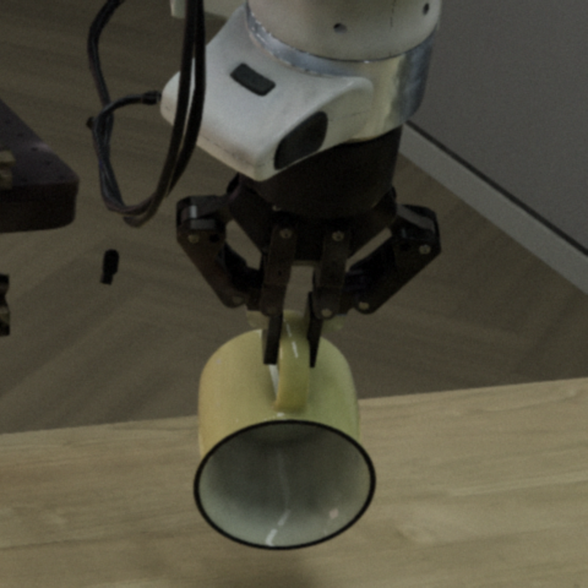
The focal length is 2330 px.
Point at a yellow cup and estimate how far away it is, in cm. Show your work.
Location: (292, 414)
Edge pixels: (248, 332), (300, 548)
Apparent size = √((300 - 248)² + (548 - 332)²) = 222 px
Actual size ≈ 12.0 cm
Distance from the camera = focal length × actual size / apparent size = 2330 × 12.0 / 222 = 125.9 cm
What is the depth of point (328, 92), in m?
1.037
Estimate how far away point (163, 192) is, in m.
0.973
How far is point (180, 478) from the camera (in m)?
1.410
